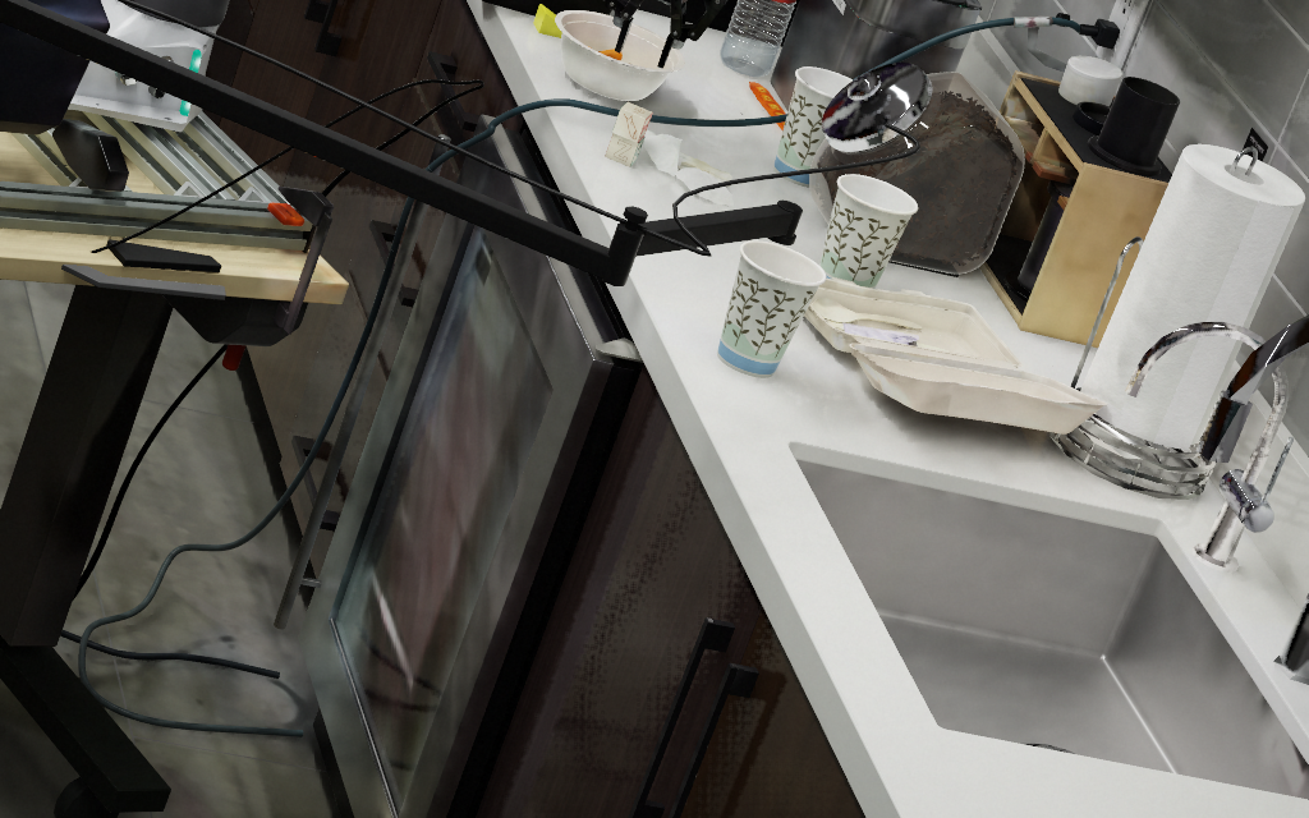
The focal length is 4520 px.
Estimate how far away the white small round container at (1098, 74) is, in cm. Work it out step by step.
Actual size ~ 6.0 cm
Edges: (1063, 73), (1115, 91)
Size in pixels = sqrt((1115 - 1063)**2 + (91 - 73)**2) = 55 px
Distance = focal length * actual size / size in pixels = 4520 * 6.0 / 55 = 493.1 cm
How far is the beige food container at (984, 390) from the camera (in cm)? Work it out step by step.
Actual size ~ 28.2 cm
Edges: (813, 325), (1082, 392)
Size in pixels = sqrt((1082 - 813)**2 + (392 - 325)**2) = 277 px
Distance = focal length * actual size / size in pixels = 4520 * 28.2 / 277 = 460.2 cm
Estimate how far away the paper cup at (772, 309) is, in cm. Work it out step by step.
Actual size ~ 13.3 cm
Edges: (757, 376), (786, 248)
Size in pixels = sqrt((786 - 757)**2 + (376 - 248)**2) = 131 px
Distance = focal length * actual size / size in pixels = 4520 * 13.3 / 131 = 458.9 cm
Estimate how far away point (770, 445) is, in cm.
432.5
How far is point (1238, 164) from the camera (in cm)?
450.8
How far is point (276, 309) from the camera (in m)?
4.631
